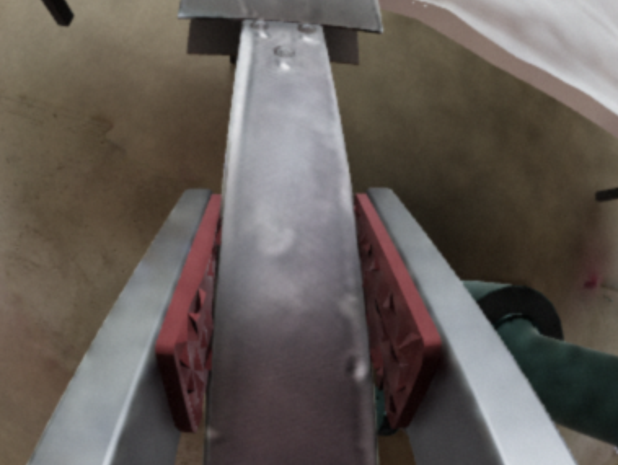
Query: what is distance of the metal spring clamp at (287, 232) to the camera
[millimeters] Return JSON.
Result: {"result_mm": 63}
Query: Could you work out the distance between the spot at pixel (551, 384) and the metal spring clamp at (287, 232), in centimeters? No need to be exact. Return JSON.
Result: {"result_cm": 76}
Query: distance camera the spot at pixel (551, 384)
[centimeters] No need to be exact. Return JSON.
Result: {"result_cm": 58}
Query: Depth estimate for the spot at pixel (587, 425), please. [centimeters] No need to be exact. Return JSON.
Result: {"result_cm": 48}
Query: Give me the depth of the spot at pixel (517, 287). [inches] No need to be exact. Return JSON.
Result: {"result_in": 32}
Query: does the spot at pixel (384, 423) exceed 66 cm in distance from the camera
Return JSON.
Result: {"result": true}
